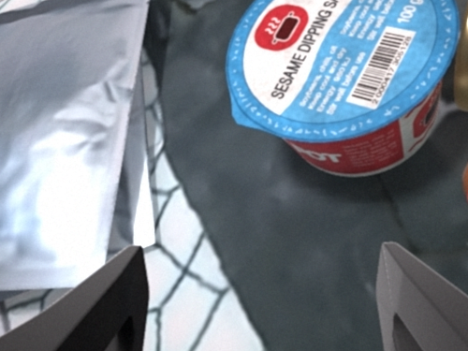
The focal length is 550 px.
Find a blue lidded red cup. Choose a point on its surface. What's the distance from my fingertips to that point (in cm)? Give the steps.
Where the fingertips would meet: at (262, 266), depth ≈ 11.8 cm
Blue lidded red cup: at (364, 111), depth ≈ 17.3 cm
Forward = object depth - fingertip depth = 17.3 - 11.8 = 5.5 cm
Right of the fingertips ≈ 3.3 cm
Down from the fingertips ≈ -3.9 cm
Total distance = sqrt(forward^2 + right^2 + down^2) = sqrt(5.5^2 + 3.3^2 + (-3.9)^2) = 7.5 cm
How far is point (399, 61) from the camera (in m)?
0.177
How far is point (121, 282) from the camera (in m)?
0.097
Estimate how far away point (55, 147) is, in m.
0.238
